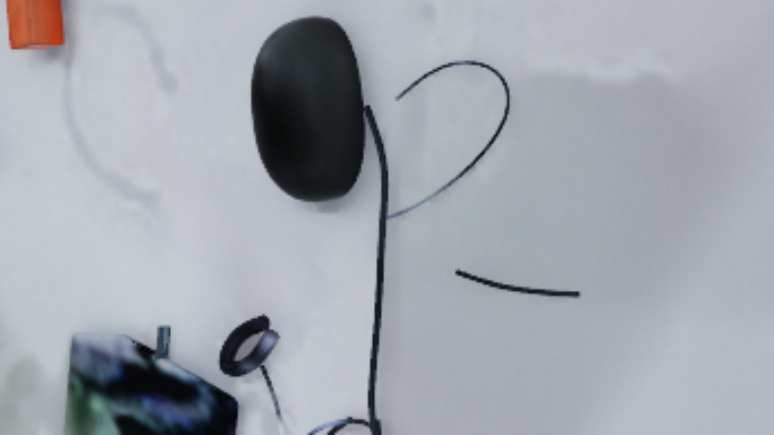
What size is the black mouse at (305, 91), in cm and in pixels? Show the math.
True size ~ 11.9 cm
Edge pixels: (299, 18), (316, 203)
Apparent size = sqrt((316 - 299)**2 + (203 - 18)**2) = 186 px
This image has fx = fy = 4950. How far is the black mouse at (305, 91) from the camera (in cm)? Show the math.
Distance from the camera = focal length * true size / apparent size = 4950 * 11.9 / 186 = 316.7 cm
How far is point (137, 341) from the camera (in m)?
3.354
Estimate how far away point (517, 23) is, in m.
3.040
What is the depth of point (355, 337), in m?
3.176
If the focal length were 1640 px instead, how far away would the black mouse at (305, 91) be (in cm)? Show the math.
Distance from the camera = focal length * true size / apparent size = 1640 * 11.9 / 186 = 104.9 cm
